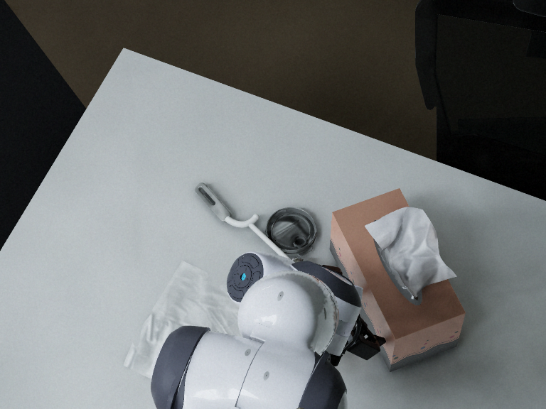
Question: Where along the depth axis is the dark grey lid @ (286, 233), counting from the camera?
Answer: Approximately 236 cm.

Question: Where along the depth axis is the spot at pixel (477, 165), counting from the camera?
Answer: Approximately 254 cm.

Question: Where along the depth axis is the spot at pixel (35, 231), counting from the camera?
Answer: Approximately 237 cm.

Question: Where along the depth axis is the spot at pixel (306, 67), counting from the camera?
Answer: Approximately 342 cm.

